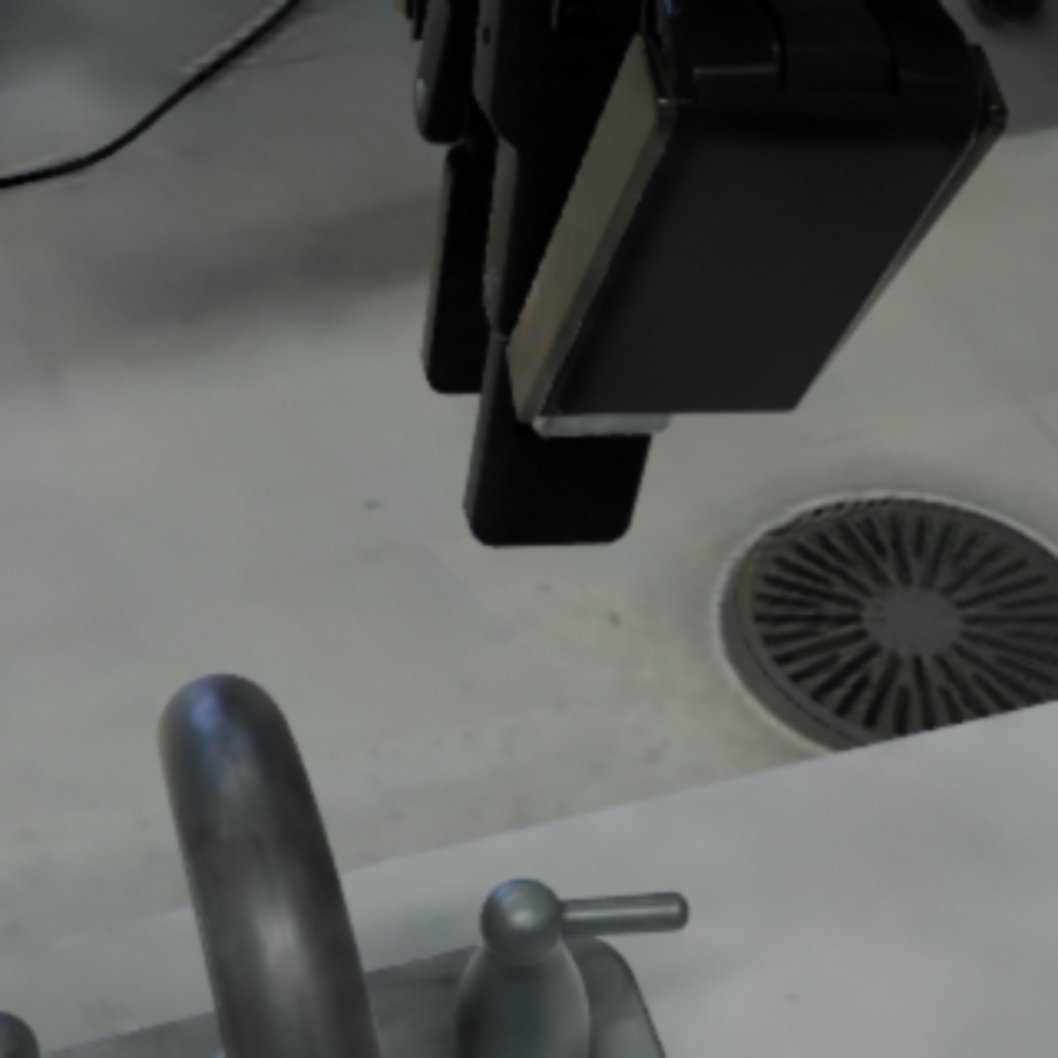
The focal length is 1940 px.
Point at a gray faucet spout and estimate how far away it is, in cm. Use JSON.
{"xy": [279, 920], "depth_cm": 25.3}
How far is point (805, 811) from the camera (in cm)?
47.6
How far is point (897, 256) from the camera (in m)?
0.187
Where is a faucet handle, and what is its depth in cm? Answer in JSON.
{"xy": [537, 1016], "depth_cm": 38.1}
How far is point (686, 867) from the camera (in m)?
0.463
